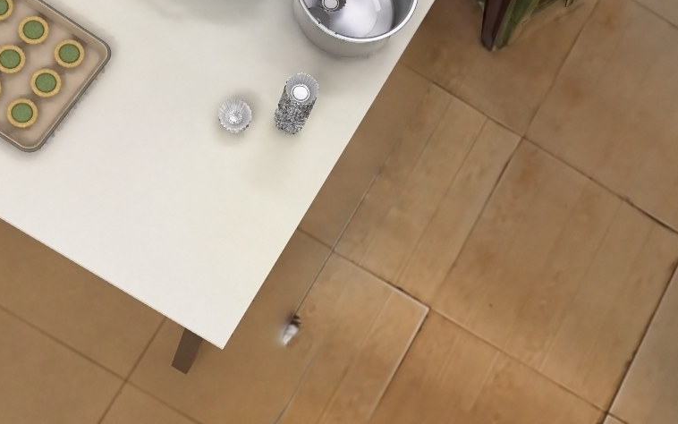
How far off is the spot at (315, 326) from whoever took this picture?
[A] 2.9m
[B] 0.8m
[C] 1.5m
[D] 5.6m
Answer: [A] 2.9m
Quick one: the spot at (420, 200) nearer the lens than the spot at (328, 3)?
[A] No
[B] Yes
Answer: [A] No
depth of the spot at (222, 227)
[A] 1.2m
[B] 3.8m
[C] 2.1m
[D] 7.0m
Answer: [C] 2.1m
